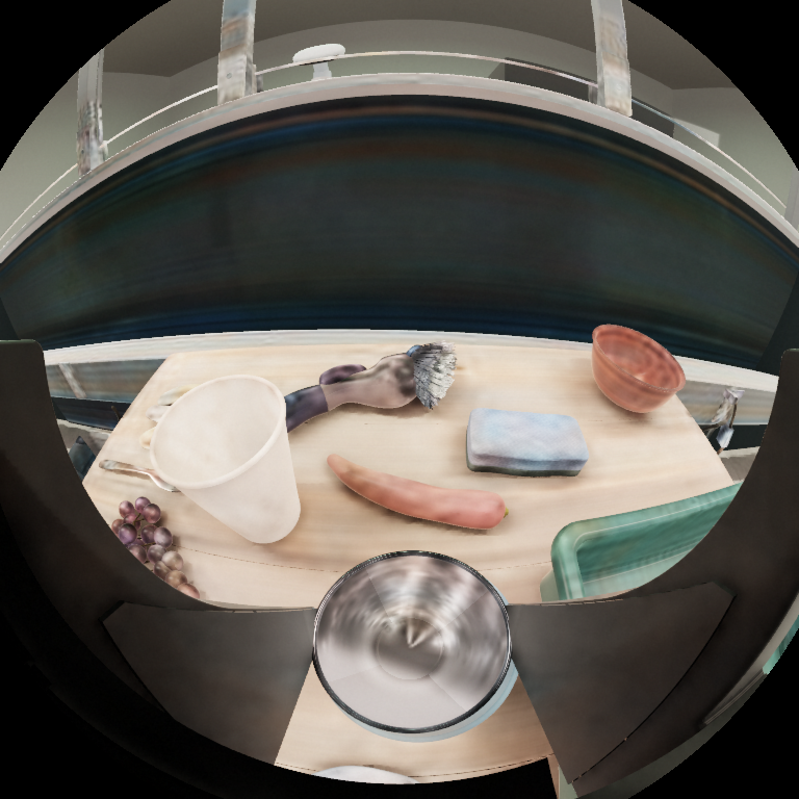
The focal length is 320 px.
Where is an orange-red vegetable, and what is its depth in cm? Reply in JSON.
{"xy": [442, 505], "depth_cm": 22.0}
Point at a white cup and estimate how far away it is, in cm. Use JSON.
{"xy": [248, 440], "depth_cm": 22.6}
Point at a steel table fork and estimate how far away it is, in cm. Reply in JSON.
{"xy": [102, 464], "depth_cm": 25.1}
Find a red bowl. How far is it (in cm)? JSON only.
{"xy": [628, 385], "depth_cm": 28.6}
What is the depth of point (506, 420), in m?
0.279
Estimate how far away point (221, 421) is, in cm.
20.8
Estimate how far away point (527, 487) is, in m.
0.256
